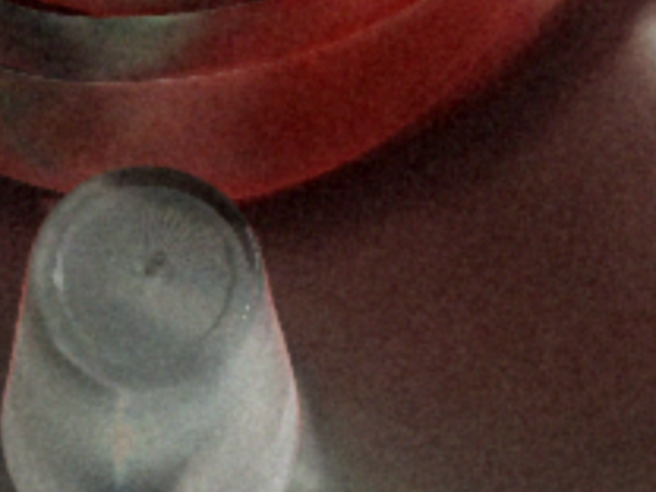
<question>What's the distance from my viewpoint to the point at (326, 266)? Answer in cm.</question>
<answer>94.6cm</answer>
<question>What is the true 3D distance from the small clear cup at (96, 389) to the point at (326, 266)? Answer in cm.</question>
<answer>10.0cm</answer>
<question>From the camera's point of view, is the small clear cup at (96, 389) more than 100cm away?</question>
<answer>No</answer>
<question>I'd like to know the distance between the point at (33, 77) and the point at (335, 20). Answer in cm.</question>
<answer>4.8cm</answer>
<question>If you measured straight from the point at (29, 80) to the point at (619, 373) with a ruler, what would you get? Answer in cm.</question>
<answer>11.9cm</answer>
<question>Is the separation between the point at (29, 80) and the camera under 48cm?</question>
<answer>No</answer>
